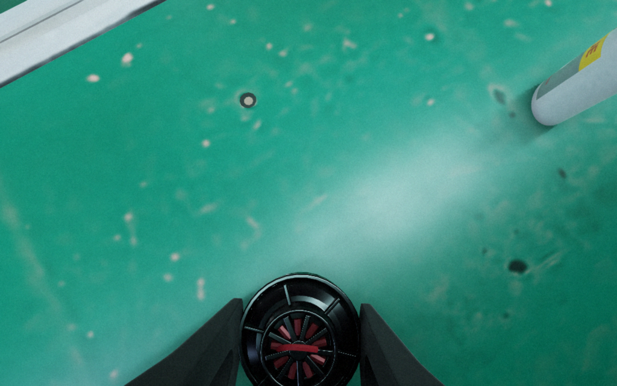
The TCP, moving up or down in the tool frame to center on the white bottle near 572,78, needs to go 6.8 cm up.
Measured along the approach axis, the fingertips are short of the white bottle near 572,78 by 6.5 cm.
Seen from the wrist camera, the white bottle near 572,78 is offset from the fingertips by 11.1 cm right.
